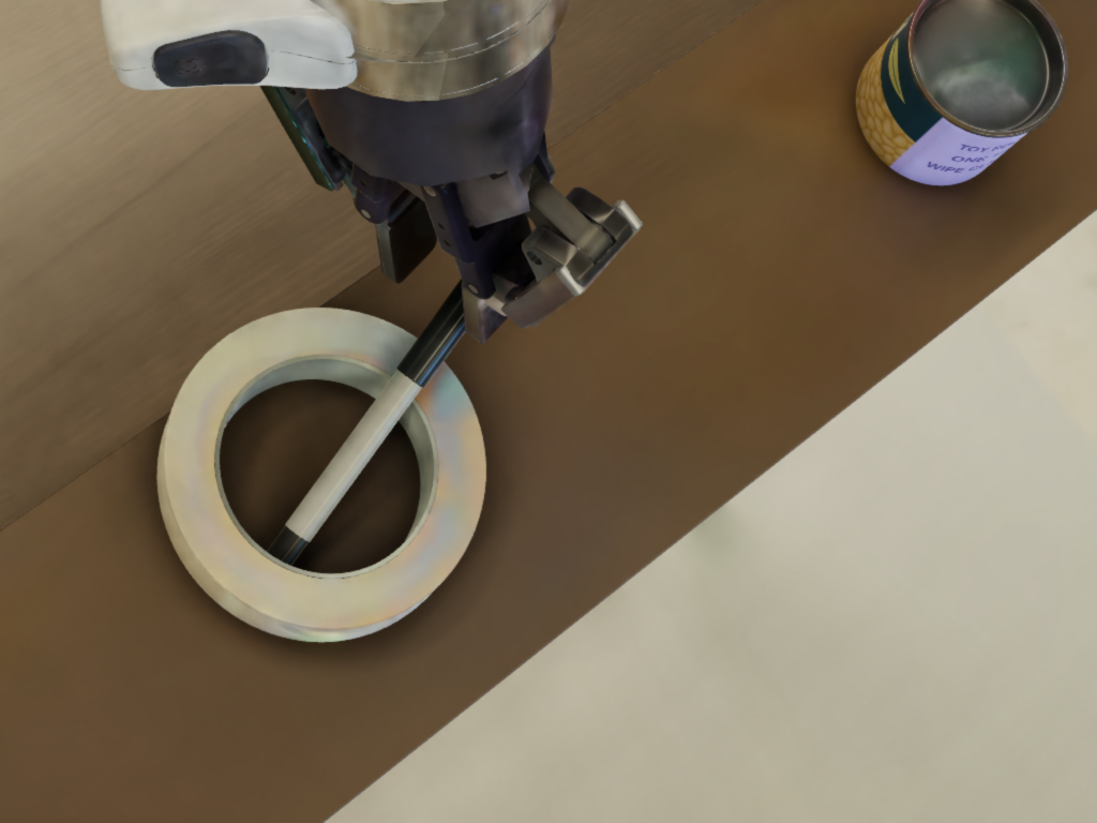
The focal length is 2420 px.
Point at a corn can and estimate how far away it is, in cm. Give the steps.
Pixel: (941, 92)
Opposite edges: (872, 148), (1046, 11)
Size in the image = sqrt((1046 - 872)^2 + (148 - 11)^2) = 221 px
Actual size: about 8.4 cm
Depth = focal length * actual size / size in the image = 2420 * 8.4 / 221 = 92.0 cm
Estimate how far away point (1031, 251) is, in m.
0.951
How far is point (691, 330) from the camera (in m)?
0.906
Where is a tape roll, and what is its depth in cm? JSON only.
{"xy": [309, 346], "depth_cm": 84.2}
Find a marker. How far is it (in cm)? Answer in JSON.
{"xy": [372, 437], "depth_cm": 83.5}
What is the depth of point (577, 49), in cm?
107.0
